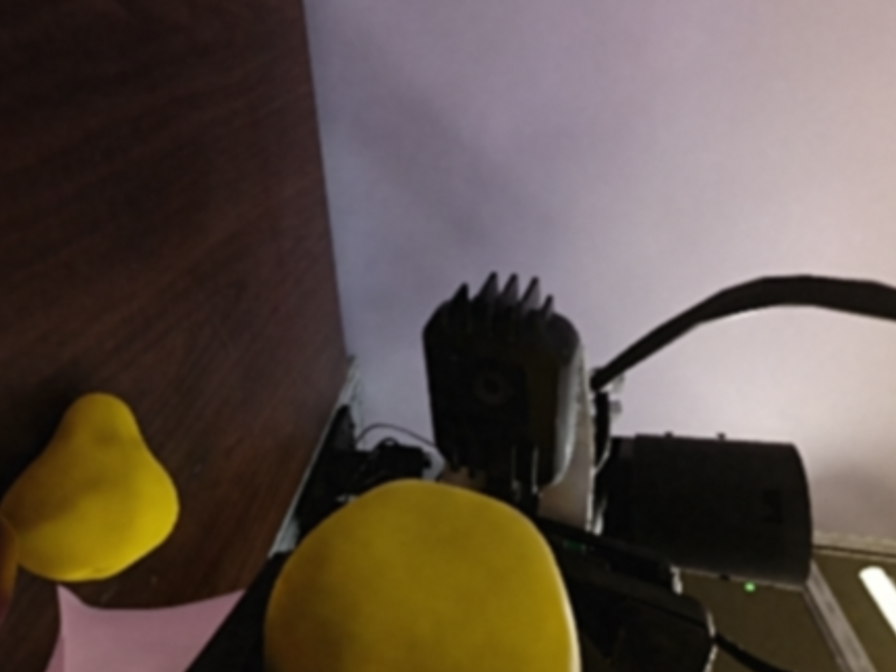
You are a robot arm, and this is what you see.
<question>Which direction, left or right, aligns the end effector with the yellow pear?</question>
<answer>It's left for the yellow pear.</answer>
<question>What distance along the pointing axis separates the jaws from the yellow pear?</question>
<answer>Estimated 9.2cm.</answer>
